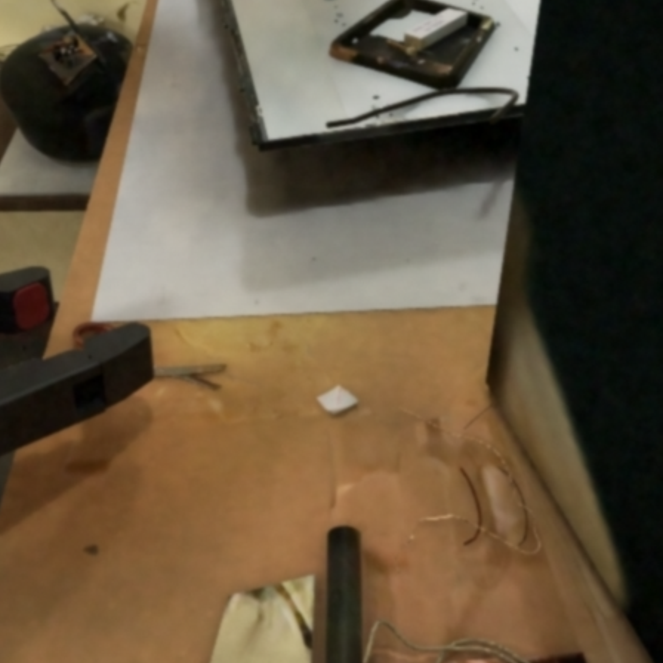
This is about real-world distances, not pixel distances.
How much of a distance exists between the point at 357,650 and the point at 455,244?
407 mm

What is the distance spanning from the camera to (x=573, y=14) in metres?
0.438

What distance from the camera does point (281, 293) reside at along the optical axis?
75.9cm

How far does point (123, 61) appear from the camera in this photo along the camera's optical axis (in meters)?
1.468

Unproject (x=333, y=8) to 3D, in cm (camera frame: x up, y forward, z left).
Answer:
(37.0, 103.1, -0.1)

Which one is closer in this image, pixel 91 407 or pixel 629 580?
pixel 629 580

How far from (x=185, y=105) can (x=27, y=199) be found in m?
0.578

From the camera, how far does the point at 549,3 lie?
45.7 cm

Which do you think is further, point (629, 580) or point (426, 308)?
point (426, 308)

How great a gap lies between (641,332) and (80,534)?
0.389m

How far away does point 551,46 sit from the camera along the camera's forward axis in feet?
1.526

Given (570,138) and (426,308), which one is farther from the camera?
(426,308)

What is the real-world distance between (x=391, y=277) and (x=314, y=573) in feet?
0.976

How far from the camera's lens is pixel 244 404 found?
0.672 meters

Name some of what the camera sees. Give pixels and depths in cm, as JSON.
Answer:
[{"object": "television back cabinet", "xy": [244, 86], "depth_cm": 83.2}, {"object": "cream angular plate", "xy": [250, 645], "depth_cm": 52.3}, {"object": "black tray", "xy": [431, 67], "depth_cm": 92.0}]

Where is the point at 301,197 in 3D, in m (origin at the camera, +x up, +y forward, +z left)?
(0.129, 0.856, 0.030)

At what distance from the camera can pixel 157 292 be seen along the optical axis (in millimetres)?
766

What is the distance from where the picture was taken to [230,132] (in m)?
0.942
